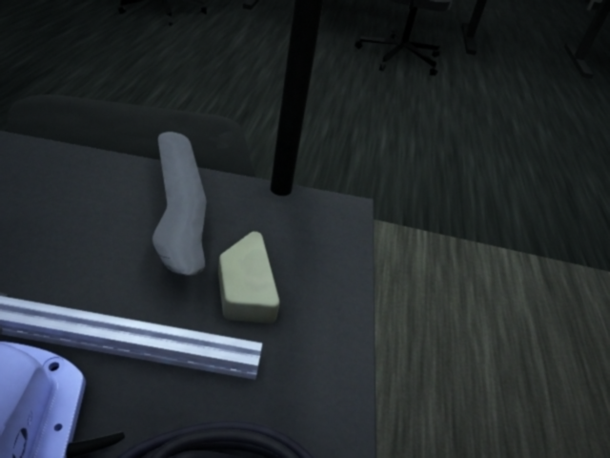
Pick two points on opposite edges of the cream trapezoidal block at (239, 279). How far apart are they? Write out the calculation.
Physical size: about 5.6 cm
Endpoints: (219, 282), (272, 276)
Apparent size = sqrt((272 - 219)^2 + (282 - 276)^2) = 53 px
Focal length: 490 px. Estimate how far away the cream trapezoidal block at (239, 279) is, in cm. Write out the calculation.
Distance from the camera = focal length * physical size / apparent size = 490 * 5.6 / 53 = 51.8 cm
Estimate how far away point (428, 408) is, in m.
1.485
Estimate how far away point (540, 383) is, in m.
1.610
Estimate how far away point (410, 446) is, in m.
1.390
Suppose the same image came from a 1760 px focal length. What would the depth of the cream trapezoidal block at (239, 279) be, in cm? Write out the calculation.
Distance from the camera = focal length * physical size / apparent size = 1760 * 5.6 / 53 = 186.0 cm
